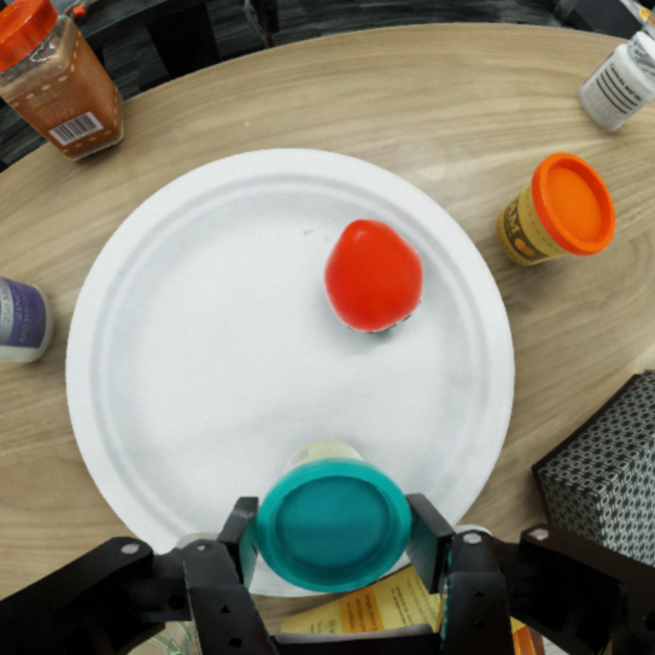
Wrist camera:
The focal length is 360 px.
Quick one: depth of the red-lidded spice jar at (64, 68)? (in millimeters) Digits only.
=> 104
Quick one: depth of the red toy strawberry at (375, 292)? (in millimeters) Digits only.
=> 134
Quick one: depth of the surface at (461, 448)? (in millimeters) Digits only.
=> 159
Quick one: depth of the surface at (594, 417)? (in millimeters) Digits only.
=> 176
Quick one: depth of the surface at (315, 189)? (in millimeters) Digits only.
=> 163
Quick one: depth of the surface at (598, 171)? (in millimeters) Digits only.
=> 196
